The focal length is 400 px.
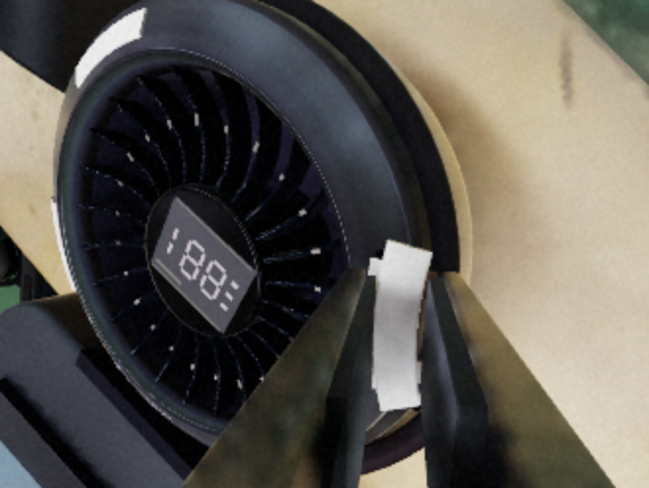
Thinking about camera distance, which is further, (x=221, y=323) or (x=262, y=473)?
(x=221, y=323)

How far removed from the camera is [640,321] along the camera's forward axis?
5.97 inches

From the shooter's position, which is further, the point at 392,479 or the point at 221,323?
the point at 392,479

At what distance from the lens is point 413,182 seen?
115mm

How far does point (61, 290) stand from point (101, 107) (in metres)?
0.286

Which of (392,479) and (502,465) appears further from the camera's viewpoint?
(392,479)

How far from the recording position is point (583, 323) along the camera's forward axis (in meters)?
0.165

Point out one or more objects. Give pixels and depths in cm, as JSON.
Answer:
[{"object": "white strip", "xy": [400, 392], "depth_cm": 8.7}]

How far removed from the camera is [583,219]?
0.528 ft

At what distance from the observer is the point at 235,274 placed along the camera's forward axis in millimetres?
147

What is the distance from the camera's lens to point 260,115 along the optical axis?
0.133 metres

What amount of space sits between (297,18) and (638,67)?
0.429ft

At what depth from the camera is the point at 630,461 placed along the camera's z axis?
0.518 ft

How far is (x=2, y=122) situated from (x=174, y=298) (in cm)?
31.0

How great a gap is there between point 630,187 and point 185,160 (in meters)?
0.173

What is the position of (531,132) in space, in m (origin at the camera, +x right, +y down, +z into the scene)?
(0.092, -0.047, 0.169)

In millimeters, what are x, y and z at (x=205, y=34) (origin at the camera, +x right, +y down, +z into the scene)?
(-30, -57, 131)

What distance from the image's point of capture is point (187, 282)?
161mm
